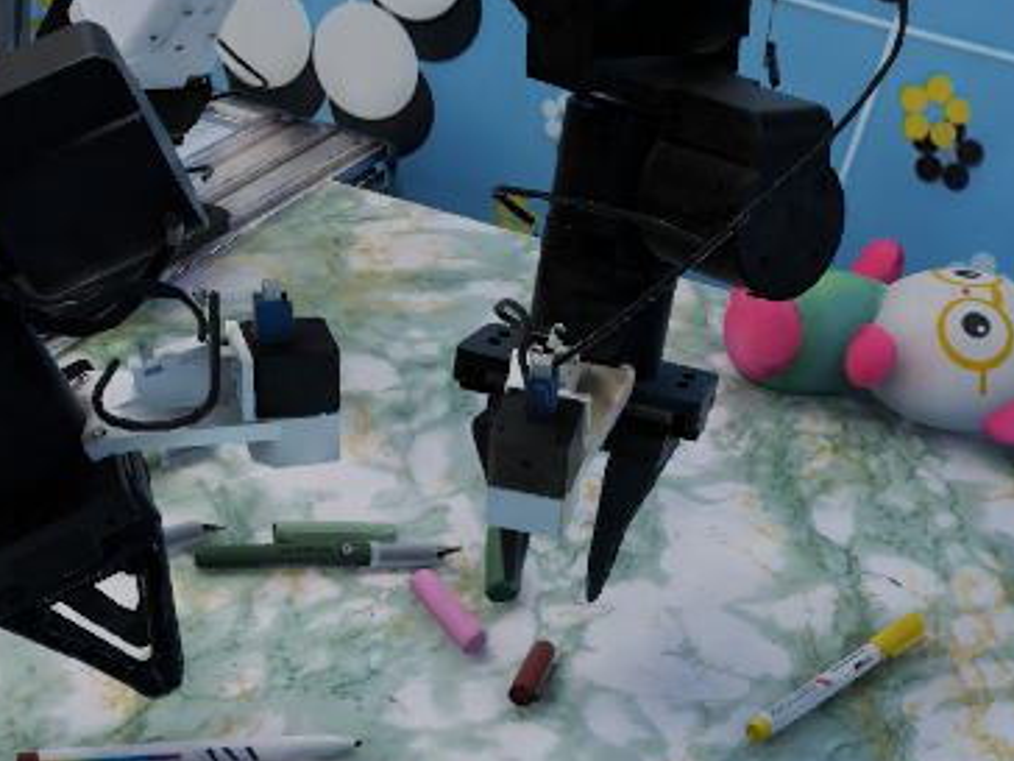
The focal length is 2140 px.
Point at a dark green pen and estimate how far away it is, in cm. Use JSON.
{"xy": [249, 553], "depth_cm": 97.4}
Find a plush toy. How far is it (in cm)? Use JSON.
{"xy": [993, 347], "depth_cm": 122.5}
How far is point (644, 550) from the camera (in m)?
1.07
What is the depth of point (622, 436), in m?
0.86
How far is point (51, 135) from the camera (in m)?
0.67
